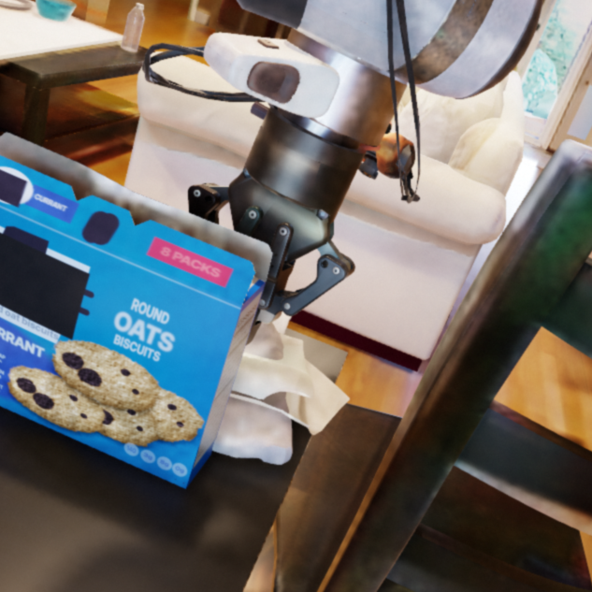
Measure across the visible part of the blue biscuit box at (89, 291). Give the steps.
Actual size: about 17.1 cm
Endpoints: (34, 420), (133, 191)
Apparent size = sqrt((133 - 34)^2 + (420 - 191)^2) = 249 px
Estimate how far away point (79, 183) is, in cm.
43.5
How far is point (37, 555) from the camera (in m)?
0.377
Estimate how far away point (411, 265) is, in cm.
196.9
